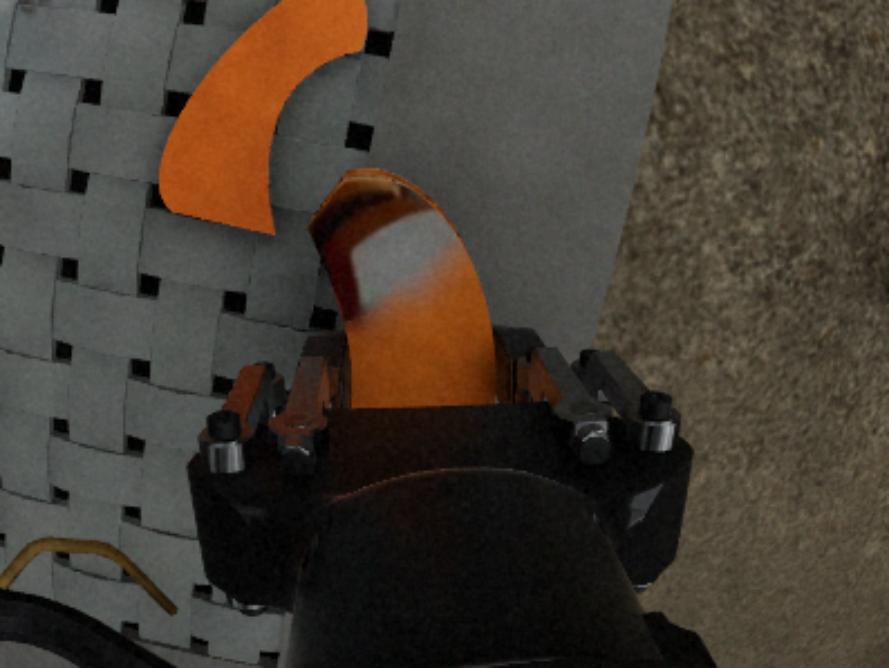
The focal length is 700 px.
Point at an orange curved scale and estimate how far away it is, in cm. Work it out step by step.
Position in the image: (401, 265)
Endpoints: (340, 309), (476, 276)
Size in the image = √((476 - 340)² + (309 - 276)²) = 140 px
Real size ≈ 3.7 cm
Distance from the camera = focal length × real size / size in the image = 700 × 3.7 / 140 = 18.5 cm
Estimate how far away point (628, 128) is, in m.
0.241
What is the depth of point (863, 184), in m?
0.644
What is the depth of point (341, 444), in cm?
12.6
